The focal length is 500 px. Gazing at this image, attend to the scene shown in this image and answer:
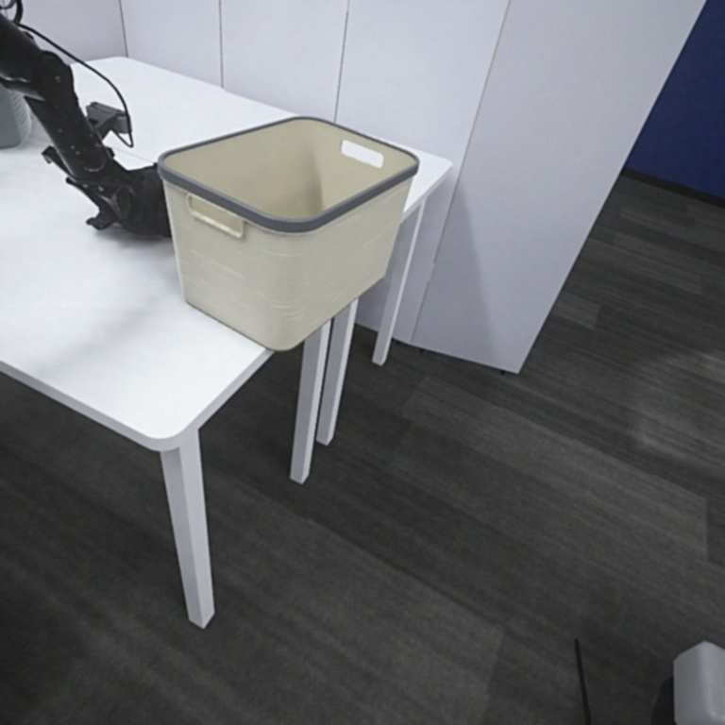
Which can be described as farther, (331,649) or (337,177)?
(331,649)

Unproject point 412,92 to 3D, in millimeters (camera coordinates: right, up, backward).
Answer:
(140, 764, -1422)

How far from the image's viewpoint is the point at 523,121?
54.04 inches

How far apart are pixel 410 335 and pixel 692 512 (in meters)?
1.088

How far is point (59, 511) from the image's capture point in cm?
127.1

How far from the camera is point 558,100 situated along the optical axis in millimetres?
1323

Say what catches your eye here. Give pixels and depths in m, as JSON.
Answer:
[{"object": "beige box", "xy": [306, 258], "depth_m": 0.629}]

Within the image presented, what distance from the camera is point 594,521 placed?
1.507 metres

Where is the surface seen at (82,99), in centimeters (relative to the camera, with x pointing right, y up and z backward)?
(-75.0, 70.4, -134.9)

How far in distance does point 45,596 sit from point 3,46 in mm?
1084

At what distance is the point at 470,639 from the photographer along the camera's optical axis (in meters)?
1.198

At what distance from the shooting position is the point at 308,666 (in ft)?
3.612

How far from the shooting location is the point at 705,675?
966 mm

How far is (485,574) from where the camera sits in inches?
52.23

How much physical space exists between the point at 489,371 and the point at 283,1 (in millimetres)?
1382

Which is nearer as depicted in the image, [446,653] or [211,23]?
[446,653]

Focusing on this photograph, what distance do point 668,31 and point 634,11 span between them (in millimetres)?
95

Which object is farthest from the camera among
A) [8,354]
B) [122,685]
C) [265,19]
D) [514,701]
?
[265,19]
